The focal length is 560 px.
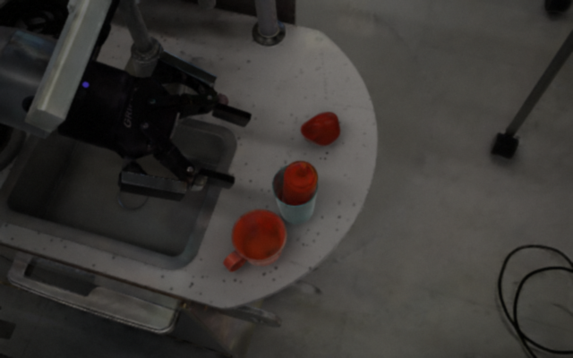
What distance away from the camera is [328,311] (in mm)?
1147

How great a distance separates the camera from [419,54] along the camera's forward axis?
1406 mm

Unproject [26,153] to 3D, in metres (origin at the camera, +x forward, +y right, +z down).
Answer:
(0.683, -0.317, -0.031)

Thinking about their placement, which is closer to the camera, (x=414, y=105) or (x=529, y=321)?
(x=529, y=321)

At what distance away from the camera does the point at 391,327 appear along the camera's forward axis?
1.130m

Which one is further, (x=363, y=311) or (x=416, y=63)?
(x=416, y=63)

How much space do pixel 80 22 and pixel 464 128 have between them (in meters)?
1.053

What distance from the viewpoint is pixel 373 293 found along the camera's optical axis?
116.0cm

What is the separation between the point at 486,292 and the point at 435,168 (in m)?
0.292

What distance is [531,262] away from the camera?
117.5cm

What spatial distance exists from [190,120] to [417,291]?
67.8cm

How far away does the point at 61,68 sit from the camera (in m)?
0.417

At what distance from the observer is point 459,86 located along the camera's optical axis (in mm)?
1362

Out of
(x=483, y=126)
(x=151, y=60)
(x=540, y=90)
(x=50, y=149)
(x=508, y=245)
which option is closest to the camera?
(x=151, y=60)

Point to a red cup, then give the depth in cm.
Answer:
(256, 243), 62.4 cm

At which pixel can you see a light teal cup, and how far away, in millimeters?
(292,212), 593 millimeters

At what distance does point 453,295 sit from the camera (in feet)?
3.780

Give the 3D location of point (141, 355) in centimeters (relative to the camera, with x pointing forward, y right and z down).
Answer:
(112.4, -29.2, 35.4)

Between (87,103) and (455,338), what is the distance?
0.898 meters

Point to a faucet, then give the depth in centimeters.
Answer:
(138, 34), 61.7 centimeters
